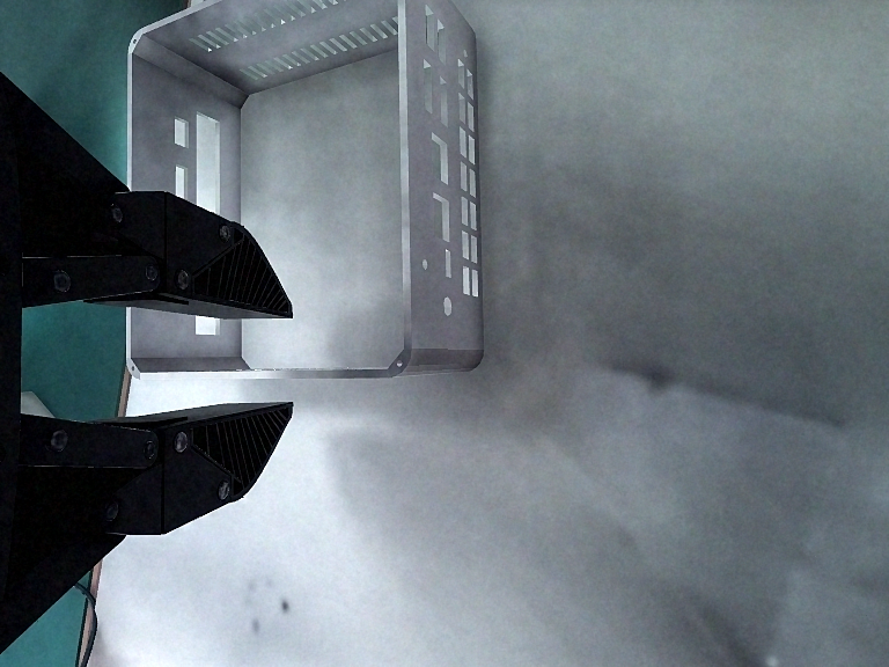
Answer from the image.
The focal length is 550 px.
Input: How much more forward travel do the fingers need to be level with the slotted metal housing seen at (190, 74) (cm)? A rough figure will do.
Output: 3 centimetres.
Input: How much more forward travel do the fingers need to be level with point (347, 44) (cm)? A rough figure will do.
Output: 3 centimetres.
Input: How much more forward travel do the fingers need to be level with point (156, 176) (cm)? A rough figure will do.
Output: 2 centimetres.
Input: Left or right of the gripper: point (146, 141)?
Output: Left.
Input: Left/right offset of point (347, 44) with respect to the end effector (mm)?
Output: Right by 22 millimetres.
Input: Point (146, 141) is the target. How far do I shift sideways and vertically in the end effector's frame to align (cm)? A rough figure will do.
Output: Left by 6 centimetres, then up by 9 centimetres.
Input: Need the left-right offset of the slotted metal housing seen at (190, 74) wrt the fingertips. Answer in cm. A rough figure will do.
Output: Left by 5 centimetres.
